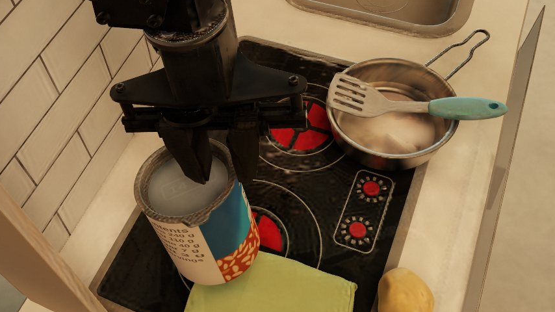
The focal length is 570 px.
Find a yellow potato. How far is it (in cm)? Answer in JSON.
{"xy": [409, 296], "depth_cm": 35.5}
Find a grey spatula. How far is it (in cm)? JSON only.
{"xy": [457, 111], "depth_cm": 41.4}
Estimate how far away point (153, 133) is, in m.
0.484
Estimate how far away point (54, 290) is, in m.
0.330
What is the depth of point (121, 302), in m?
0.400
